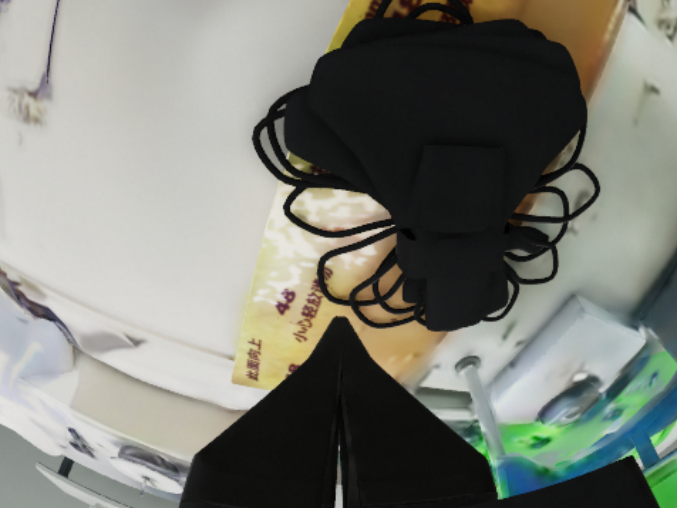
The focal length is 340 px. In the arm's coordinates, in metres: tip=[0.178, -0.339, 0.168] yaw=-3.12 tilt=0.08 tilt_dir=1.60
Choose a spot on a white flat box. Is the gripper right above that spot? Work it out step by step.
White flat box: at (593, 335)
Where the gripper would land: (341, 189)
Error right in the image ≈ 0.280 m
Error up in the image ≈ -0.154 m
Image right, in the arm's axes = (cos(yaw), sin(yaw)) = (cos(-3.12), sin(-3.12)) = (-1.000, -0.022)
Image up, in the arm's axes = (-sin(yaw), cos(yaw)) = (0.022, -1.000)
Move = error right · image right + error up · image up = 0.280 · (-1.000, -0.022) + (-0.154) · (0.022, -1.000) = (-0.283, 0.148) m
New position = tip + move = (0.178, -0.339) + (-0.283, 0.148) = (-0.105, -0.191) m
Length of the move = √((-0.283)² + 0.148²) = 0.319 m
Lined up (within 0.02 m)? 0.319 ≥ 0.02, so no
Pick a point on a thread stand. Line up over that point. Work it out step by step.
Thread stand: at (515, 467)
Where the gripper would land: (341, 189)
Error right in the image ≈ 0.146 m
Error up in the image ≈ -0.185 m
Image right, in the arm's axes = (cos(yaw), sin(yaw)) = (cos(-3.12), sin(-3.12)) = (-1.000, -0.022)
Image up, in the arm's axes = (-sin(yaw), cos(yaw)) = (0.022, -1.000)
Move = error right · image right + error up · image up = 0.146 · (-1.000, -0.022) + (-0.185) · (0.022, -1.000) = (-0.150, 0.182) m
New position = tip + move = (0.178, -0.339) + (-0.150, 0.182) = (0.028, -0.157) m
Length of the move = √((-0.150)² + 0.182²) = 0.236 m
Already lined up (within 0.02 m)? 0.236 ≥ 0.02, so no
